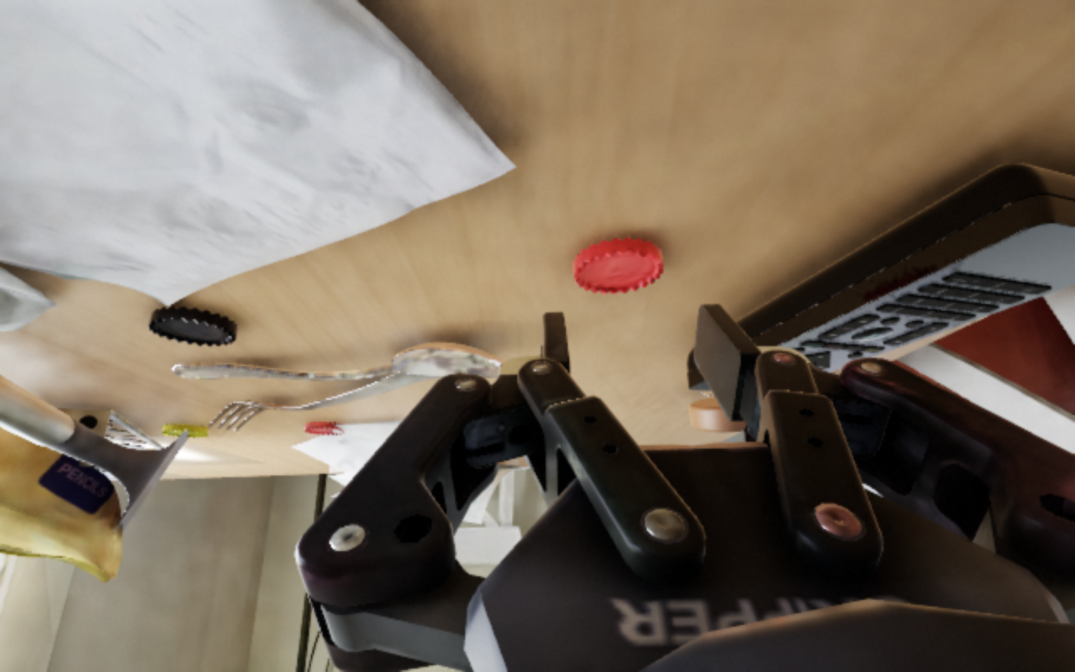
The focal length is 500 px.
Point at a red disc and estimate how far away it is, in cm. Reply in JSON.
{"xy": [592, 271], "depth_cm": 18.4}
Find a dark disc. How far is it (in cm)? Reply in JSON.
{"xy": [214, 328], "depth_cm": 22.0}
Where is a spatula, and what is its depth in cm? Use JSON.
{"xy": [128, 469], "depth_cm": 33.2}
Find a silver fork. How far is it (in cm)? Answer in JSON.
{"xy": [373, 388], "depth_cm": 31.4}
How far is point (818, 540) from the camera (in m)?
0.071
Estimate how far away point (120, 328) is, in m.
0.229
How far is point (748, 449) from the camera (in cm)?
9.8
